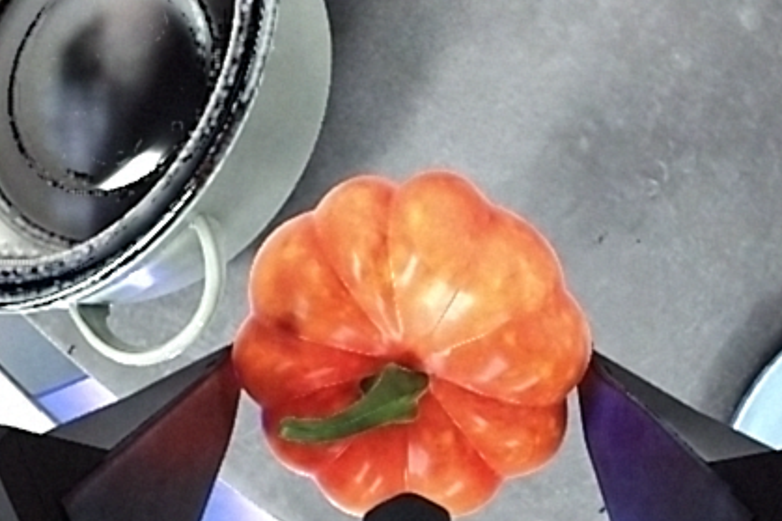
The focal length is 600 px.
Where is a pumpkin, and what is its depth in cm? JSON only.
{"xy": [417, 394], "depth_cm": 10.6}
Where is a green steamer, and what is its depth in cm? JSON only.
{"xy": [79, 99], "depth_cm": 28.8}
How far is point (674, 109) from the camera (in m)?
0.314
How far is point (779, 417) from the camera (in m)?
0.313
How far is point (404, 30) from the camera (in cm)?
32.3
